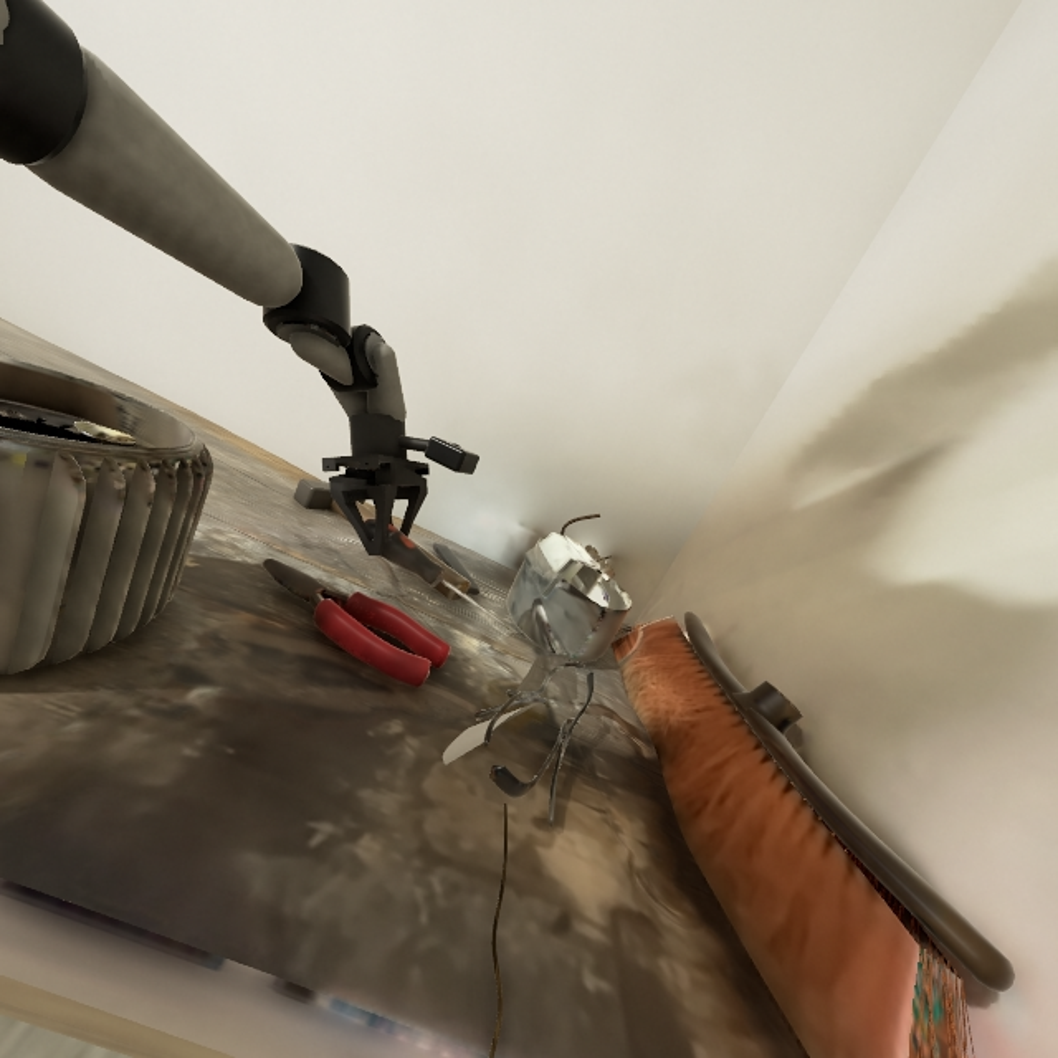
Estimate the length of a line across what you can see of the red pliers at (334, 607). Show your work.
Real size ~ 18.1 cm
Opposite edges: (262, 564), (436, 669)
Apparent size = sqrt((436 - 262)**2 + (669 - 564)**2) = 203 px
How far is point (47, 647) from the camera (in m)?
0.177
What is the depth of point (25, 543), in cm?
16.0
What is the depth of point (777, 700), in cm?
29.3
